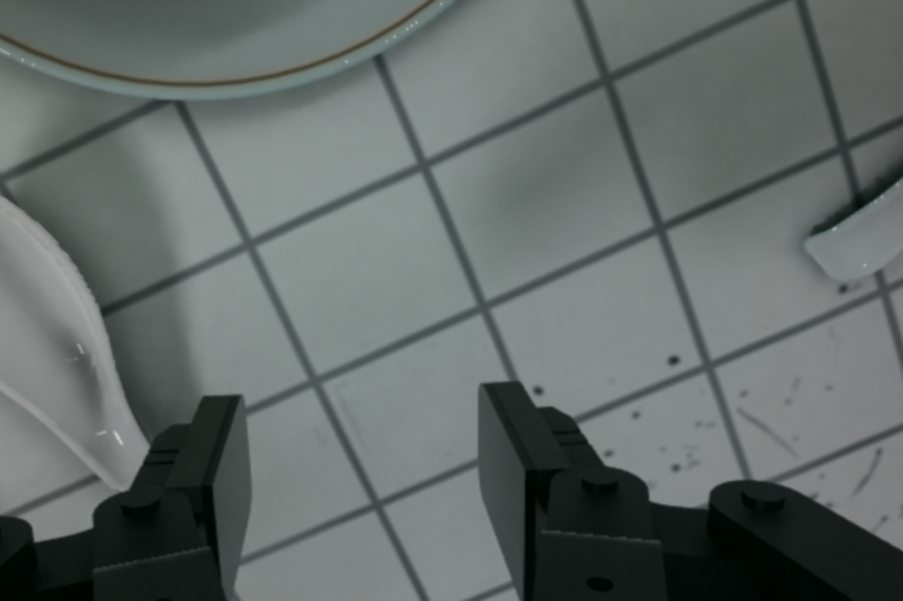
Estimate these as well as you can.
Query: If the gripper moves 4 inches in the direction it points, is it still short of the plain pale spoon seen at x=869, y=228, or not?
(a) Yes (b) No
Result: b
Query: Relative to the gripper, is the plain pale spoon seen at x=869, y=228 on the left?
(a) No (b) Yes
Result: a
Query: My hand camera: how far up or down to the plain pale spoon seen at x=869, y=228 from my aim?
(a) down 1.0 inches (b) up 1.0 inches
Result: b
